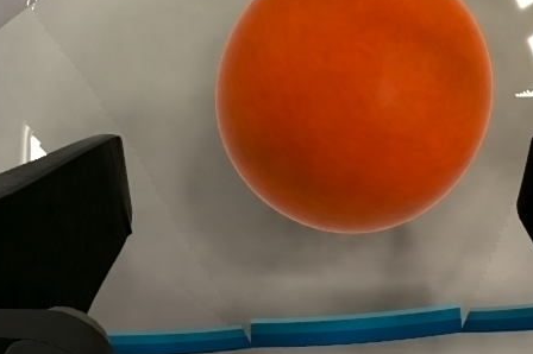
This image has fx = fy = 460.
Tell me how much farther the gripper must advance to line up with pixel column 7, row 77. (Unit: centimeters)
~16 centimeters

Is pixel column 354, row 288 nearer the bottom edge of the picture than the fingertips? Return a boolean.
True

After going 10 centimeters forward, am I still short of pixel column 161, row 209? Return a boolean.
False

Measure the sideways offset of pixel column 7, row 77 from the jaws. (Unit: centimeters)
Left 19 centimeters

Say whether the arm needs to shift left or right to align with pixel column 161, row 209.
Left

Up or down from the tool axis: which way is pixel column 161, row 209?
Down

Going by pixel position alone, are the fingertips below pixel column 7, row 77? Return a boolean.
True

